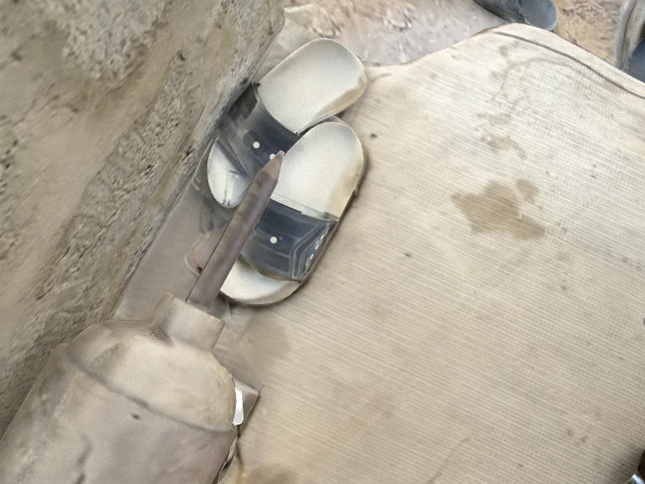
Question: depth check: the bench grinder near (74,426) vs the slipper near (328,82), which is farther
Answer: slipper

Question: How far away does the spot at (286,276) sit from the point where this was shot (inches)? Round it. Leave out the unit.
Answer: 24

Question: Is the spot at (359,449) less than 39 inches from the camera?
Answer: yes

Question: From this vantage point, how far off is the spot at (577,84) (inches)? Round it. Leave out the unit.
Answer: 28

